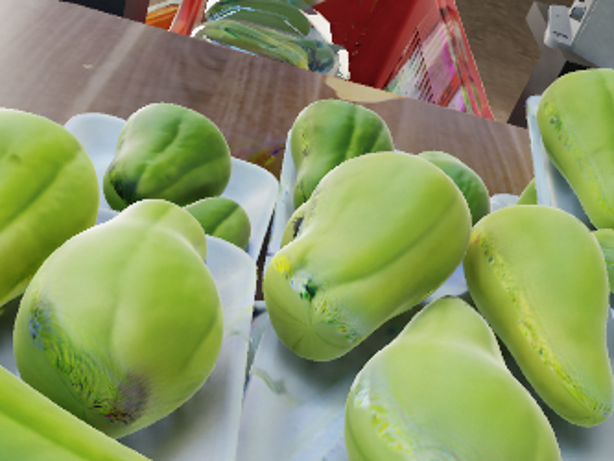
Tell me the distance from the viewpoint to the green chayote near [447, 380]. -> 9 inches.
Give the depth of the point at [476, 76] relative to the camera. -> 37 inches.
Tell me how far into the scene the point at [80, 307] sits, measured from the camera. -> 8 inches.
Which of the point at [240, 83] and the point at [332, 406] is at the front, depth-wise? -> The point at [332, 406].
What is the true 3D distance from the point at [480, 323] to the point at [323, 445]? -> 3 inches.
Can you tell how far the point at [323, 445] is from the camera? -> 11 inches.
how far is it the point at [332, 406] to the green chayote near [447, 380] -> 3 inches.
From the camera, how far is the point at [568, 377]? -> 11 inches.
